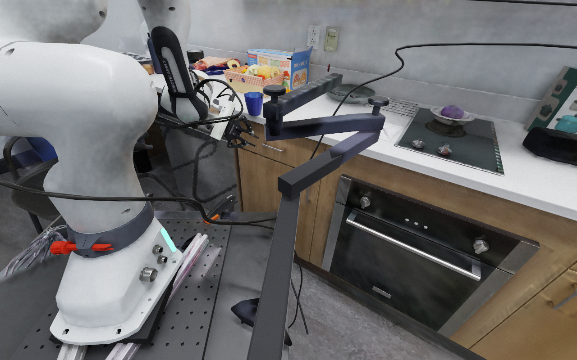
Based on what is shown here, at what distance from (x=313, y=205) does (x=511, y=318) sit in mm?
795

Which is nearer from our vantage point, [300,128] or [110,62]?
[110,62]

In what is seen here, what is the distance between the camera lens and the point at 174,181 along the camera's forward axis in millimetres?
2046

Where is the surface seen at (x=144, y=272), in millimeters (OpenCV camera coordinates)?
(-244, 156, 403)

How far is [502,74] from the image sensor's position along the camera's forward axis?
99.9cm

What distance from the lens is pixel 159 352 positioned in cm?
39.5

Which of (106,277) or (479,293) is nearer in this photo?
(106,277)

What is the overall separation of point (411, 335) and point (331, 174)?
0.893m

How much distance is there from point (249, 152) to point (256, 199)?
0.916ft

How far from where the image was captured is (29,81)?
0.238m

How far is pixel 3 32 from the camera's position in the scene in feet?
0.845

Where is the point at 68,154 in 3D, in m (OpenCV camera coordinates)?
(-0.258, -0.030, 0.279)

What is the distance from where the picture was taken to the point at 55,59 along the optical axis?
241 mm

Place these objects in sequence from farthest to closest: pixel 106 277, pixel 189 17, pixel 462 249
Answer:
pixel 462 249
pixel 189 17
pixel 106 277

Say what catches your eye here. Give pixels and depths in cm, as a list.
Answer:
- blue plastic cup [255,110]: 96.4 cm
- oven door [411,258]: 90.5 cm
- black pouch [560,142]: 73.5 cm

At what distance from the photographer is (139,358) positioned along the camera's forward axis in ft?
1.270

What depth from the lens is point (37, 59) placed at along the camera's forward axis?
241 millimetres

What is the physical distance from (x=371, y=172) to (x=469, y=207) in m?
0.305
